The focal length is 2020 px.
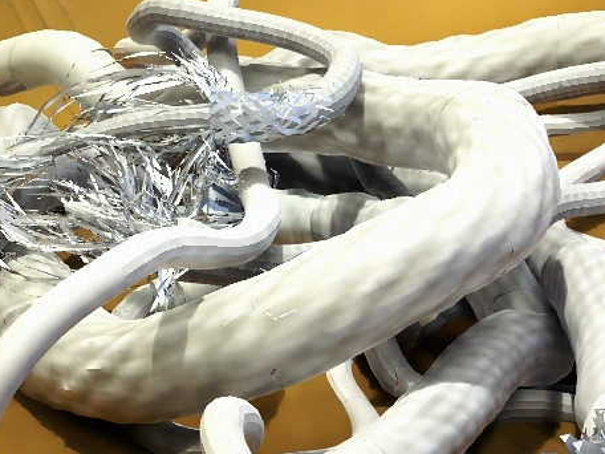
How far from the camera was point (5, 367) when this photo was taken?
0.275 metres

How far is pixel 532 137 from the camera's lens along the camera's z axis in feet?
1.124

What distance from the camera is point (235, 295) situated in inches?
12.38

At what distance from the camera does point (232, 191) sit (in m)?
0.407

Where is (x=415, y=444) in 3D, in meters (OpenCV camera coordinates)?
(0.017, 0.033, 0.303)

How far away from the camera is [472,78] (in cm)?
47.1

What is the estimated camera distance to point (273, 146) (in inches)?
16.18

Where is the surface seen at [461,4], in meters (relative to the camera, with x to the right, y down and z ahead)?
(0.042, -0.059, 0.535)

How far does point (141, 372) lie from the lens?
319mm

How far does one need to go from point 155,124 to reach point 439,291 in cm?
8.1

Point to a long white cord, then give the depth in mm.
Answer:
[242, 424], 286 mm

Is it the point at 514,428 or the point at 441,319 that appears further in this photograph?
the point at 441,319

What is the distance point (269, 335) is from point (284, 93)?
77 mm

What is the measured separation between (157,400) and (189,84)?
0.244 ft

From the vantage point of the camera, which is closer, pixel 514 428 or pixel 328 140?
pixel 514 428

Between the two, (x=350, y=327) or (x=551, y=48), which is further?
(x=551, y=48)

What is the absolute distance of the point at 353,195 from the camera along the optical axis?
0.398 metres
